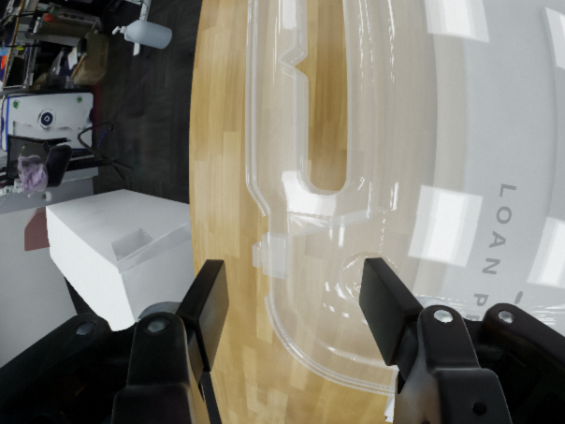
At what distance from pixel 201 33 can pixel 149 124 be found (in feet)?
4.798

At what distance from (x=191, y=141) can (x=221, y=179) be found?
75 millimetres

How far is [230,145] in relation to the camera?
0.965ft

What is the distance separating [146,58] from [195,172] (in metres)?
1.699

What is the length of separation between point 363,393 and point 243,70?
0.462 m

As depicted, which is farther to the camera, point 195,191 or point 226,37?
point 195,191

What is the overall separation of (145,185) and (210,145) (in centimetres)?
157.3

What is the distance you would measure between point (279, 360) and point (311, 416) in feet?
0.489

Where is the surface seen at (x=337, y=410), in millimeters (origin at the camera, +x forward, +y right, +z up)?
(315, 90, -326)

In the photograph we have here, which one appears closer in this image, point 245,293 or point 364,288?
point 364,288

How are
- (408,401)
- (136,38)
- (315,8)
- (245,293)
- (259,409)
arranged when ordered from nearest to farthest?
1. (408,401)
2. (315,8)
3. (245,293)
4. (259,409)
5. (136,38)

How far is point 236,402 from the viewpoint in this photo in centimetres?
44.4

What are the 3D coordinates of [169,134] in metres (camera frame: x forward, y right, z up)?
(1.379, -0.690, 0.475)

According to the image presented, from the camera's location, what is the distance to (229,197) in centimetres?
31.2

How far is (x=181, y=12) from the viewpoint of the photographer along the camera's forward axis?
3.780 ft

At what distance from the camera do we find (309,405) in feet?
1.117

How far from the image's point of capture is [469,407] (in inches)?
0.80

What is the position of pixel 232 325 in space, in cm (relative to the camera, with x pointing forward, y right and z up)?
(36.9, -8.0, -18.2)

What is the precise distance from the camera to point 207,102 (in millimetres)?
297

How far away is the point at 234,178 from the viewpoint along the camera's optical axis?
0.990 ft

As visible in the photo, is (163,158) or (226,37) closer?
(226,37)

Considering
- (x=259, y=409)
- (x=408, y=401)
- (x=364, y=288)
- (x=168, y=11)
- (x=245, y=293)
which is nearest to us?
(x=408, y=401)

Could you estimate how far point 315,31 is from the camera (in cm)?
21.5
